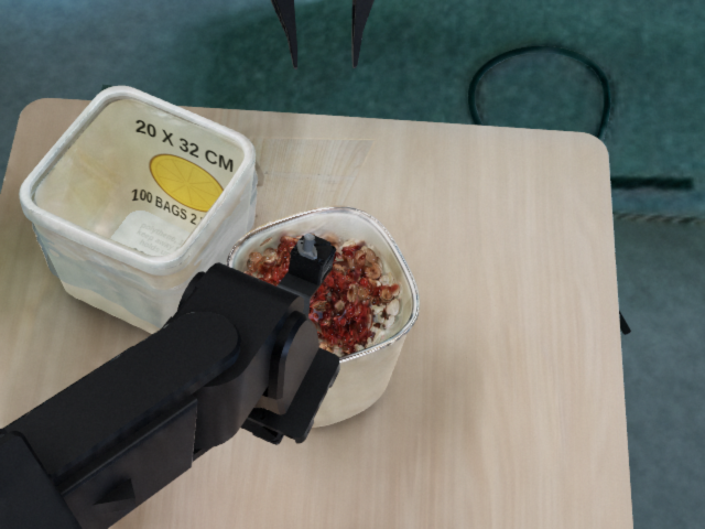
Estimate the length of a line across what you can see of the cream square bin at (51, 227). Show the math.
True size ≈ 16.4 cm
Edge pixels: (49, 149), (221, 223)
Apparent size = √((221 − 49)² + (223 − 149)²) = 187 px
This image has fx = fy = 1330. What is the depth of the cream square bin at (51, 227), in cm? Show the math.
Depth = focal length × true size / apparent size = 1330 × 16.4 / 187 = 116.6 cm
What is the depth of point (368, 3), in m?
1.18
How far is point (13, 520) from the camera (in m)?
0.65
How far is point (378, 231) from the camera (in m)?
1.13
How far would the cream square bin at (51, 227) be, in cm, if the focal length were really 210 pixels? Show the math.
Depth = focal length × true size / apparent size = 210 × 16.4 / 187 = 18.4 cm
